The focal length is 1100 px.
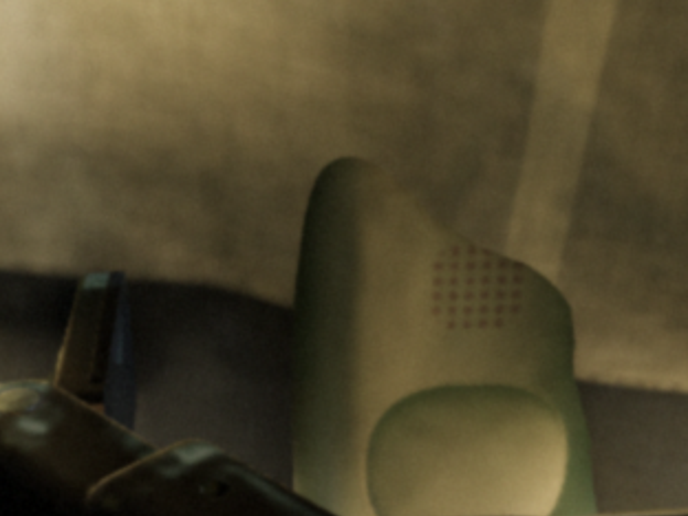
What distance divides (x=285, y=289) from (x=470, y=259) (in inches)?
1.06

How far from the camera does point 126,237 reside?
15.2cm

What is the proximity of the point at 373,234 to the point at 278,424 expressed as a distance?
1.52 inches

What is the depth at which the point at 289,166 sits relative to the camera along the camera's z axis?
0.145m

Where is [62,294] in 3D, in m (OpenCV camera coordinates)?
(-0.040, 0.005, 0.153)

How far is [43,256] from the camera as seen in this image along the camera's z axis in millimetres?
150

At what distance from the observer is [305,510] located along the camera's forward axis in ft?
0.290

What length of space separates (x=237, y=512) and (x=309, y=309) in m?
0.067

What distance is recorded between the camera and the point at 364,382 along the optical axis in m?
0.153

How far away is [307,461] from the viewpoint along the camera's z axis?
163 millimetres

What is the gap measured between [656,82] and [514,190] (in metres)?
0.022

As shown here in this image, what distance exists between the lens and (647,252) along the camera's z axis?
0.146m

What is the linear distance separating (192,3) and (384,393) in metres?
0.059

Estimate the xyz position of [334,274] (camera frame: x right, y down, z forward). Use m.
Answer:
(-0.001, 0.002, 0.149)

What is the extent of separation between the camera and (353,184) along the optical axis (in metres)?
0.143

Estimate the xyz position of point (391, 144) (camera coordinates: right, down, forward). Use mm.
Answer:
(6, -14, 140)

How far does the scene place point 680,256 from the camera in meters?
0.146

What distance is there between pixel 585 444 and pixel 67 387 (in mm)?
78
